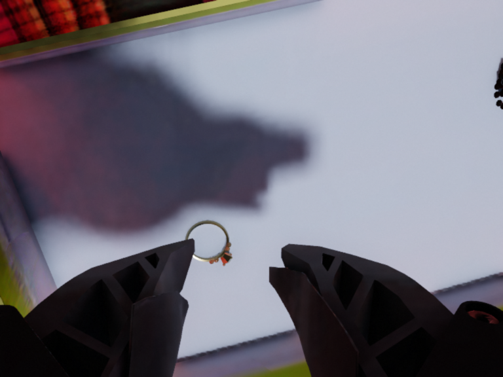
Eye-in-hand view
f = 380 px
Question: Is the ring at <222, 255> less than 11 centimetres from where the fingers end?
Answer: Yes

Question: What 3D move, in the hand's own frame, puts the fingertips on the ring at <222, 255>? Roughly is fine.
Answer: Left: 1 centimetre; down: 2 centimetres; forward: 4 centimetres

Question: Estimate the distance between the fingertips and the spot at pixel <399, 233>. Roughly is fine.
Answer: 10 centimetres

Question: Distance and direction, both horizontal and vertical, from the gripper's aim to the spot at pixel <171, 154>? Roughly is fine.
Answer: Left: 3 centimetres; up: 3 centimetres

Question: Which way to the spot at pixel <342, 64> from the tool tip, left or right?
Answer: Right

